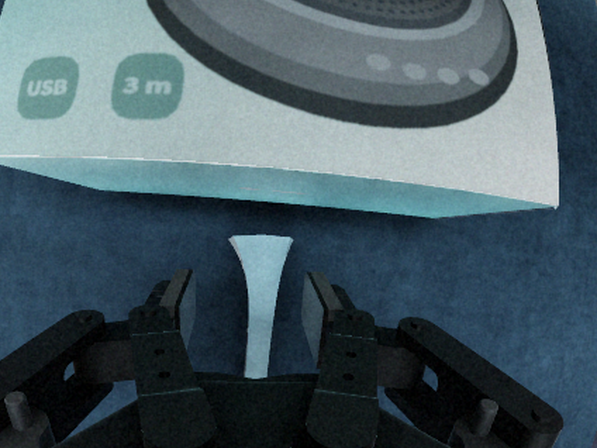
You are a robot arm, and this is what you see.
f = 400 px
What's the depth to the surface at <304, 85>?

It's roughly 90 mm from the lens.

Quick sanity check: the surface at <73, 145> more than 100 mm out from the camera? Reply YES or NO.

NO

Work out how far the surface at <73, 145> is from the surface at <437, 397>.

approx 111 mm

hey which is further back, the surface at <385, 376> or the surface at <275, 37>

Farther: the surface at <385, 376>

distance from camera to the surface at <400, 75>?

The depth is 94 mm.

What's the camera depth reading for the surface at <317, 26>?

The depth is 92 mm.

